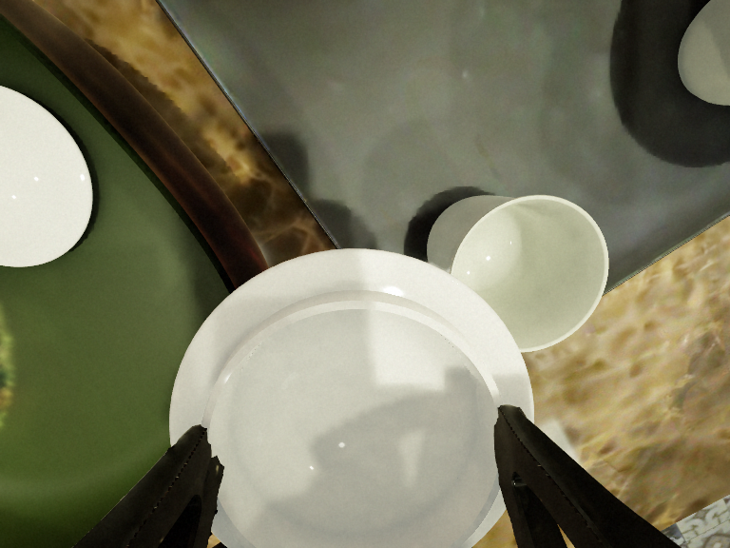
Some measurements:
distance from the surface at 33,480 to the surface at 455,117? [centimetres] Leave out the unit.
39.8
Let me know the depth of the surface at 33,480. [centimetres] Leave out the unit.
27.2
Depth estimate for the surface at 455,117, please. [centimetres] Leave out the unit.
27.3
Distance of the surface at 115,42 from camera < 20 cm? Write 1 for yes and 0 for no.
0
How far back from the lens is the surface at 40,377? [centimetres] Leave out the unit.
25.1
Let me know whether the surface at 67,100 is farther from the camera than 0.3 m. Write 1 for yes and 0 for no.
0
